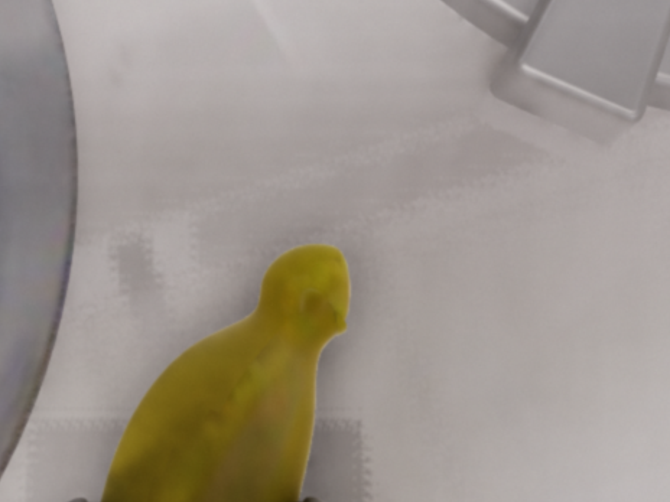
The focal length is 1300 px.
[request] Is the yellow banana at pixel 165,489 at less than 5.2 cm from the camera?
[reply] No.
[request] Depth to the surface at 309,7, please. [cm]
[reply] 16.9
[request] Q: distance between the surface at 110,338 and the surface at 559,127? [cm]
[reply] 6.3
